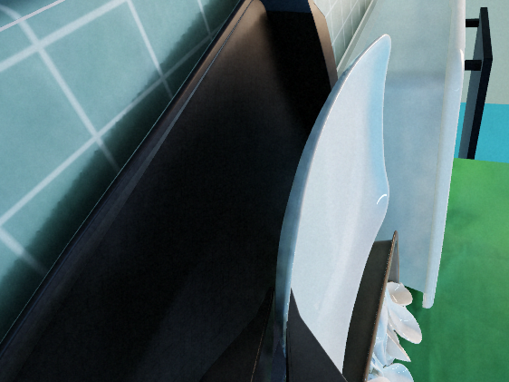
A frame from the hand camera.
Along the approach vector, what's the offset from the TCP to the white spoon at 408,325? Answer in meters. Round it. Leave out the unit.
0.31
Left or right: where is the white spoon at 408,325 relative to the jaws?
right
